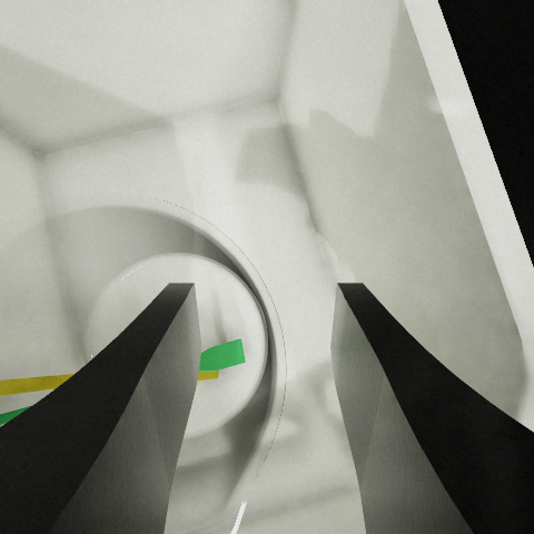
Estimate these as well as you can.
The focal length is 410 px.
Q: To grab the green stick located at (217,353), do I steer left or right?
A: left
Q: Please find the distance between the surface at (412,128) and the gripper's fingertips.
A: 57 mm
Q: Suppose you drive the end effector forward by 110 mm. Would you still come up short of the green stick located at (217,353)? True or false?
A: false
